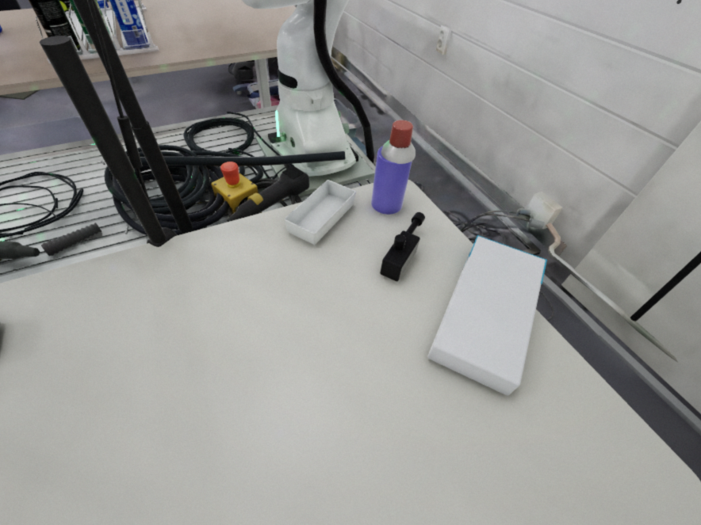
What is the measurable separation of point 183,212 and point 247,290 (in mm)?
237

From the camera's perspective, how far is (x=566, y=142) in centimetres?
155.5

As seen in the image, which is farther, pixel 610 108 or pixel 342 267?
pixel 610 108

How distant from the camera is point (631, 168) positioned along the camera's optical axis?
136.3 cm

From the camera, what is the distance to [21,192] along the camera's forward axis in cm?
73.6

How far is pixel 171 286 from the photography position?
490 mm

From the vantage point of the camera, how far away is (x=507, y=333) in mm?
431

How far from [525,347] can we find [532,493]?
5.89 inches

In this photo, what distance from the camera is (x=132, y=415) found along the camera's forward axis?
1.223 feet

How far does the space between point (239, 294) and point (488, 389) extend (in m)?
0.34

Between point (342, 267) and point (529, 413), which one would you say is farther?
point (342, 267)

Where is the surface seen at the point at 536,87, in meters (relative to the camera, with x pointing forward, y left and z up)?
(1.604, -0.810, 0.767)

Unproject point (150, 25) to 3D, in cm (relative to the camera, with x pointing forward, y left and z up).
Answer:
(103.0, 59.0, 69.5)

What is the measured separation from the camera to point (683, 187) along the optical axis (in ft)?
3.72

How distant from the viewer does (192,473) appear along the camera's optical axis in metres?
0.34

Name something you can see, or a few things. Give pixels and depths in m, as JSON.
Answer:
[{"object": "white tray", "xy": [321, 207], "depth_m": 0.614}, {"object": "black clamp", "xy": [407, 240], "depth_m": 0.528}, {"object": "spray can", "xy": [397, 157], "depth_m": 0.534}, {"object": "flat box", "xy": [470, 333], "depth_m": 0.428}, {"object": "black soda can", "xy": [52, 17], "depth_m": 0.783}]

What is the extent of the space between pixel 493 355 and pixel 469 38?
194.6 cm

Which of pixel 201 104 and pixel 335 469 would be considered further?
pixel 201 104
